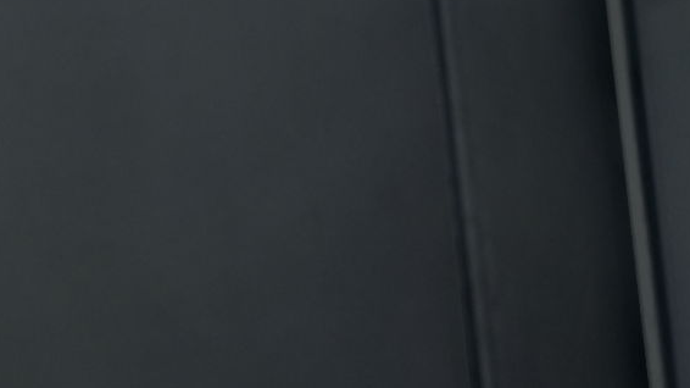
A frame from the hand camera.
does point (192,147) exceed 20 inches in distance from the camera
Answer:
no
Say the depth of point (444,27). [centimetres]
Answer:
36.4
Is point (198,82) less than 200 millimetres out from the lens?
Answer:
no
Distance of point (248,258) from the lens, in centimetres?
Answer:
34.8
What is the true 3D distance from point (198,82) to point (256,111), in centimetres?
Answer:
1.8
